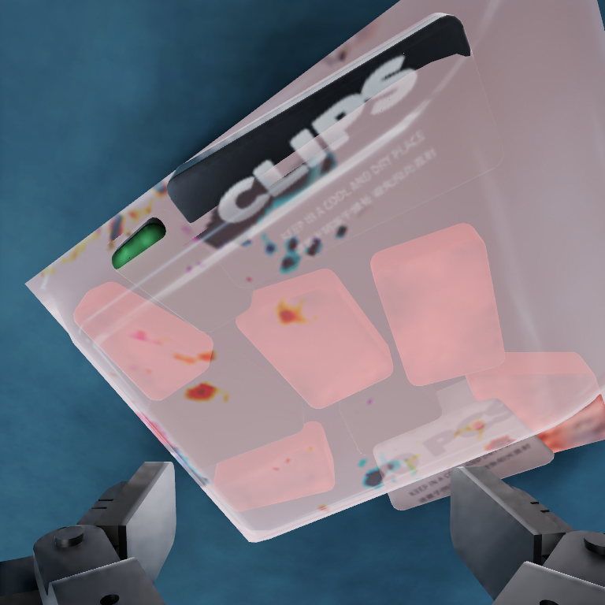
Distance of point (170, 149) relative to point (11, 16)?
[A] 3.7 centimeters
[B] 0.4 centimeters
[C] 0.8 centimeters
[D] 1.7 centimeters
[A]
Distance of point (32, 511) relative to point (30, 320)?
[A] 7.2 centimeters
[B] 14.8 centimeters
[A]
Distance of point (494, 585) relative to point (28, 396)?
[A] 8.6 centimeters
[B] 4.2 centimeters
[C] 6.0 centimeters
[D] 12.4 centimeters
[D]
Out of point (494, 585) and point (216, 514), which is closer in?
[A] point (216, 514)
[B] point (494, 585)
[B]
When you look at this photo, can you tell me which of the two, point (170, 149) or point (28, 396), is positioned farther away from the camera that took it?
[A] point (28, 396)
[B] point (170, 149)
[A]
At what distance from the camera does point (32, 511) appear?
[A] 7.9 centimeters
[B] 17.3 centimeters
[B]
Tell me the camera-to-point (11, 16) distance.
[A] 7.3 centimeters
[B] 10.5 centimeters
[B]
